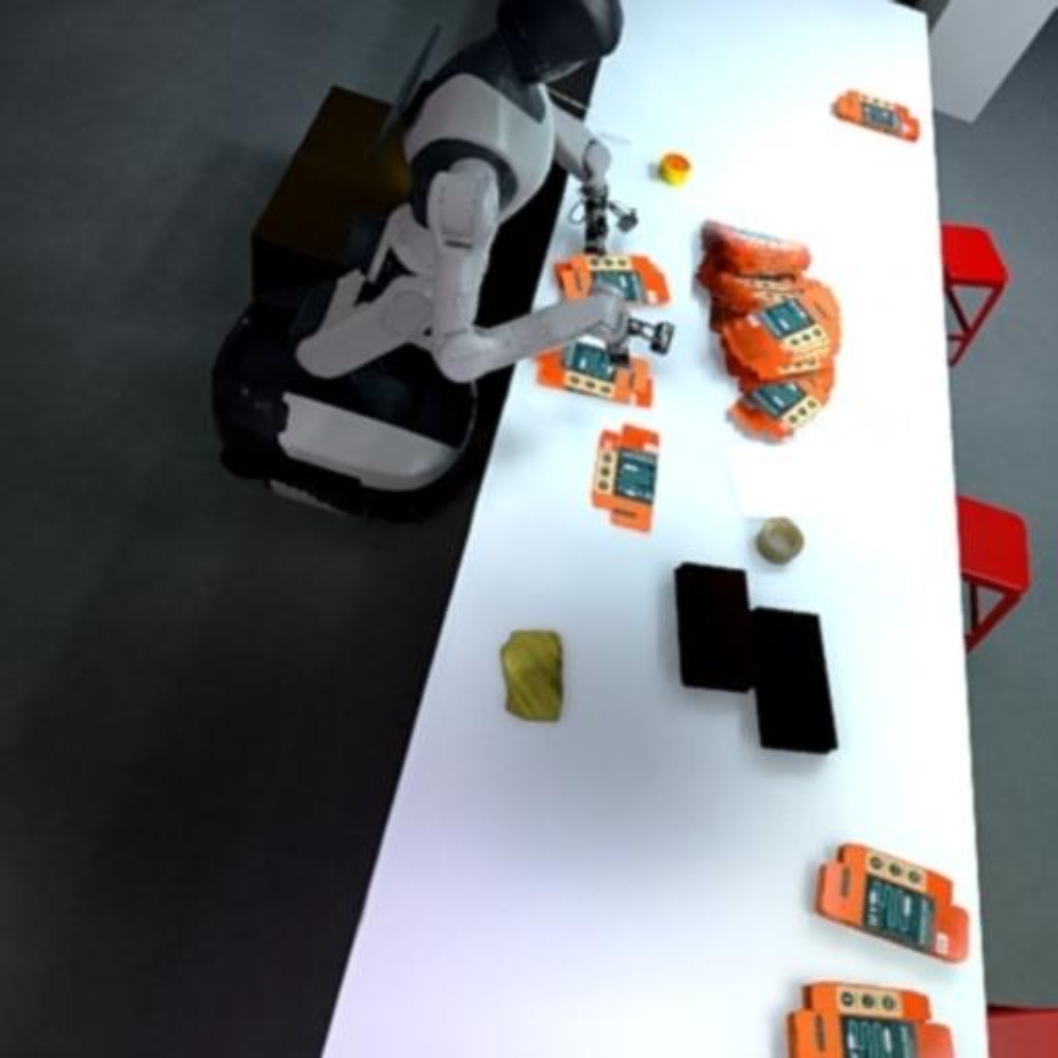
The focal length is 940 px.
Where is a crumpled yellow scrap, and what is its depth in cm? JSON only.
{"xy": [544, 691], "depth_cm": 191.4}
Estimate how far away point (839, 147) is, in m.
3.157
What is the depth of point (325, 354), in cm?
245.7
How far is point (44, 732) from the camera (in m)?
2.333
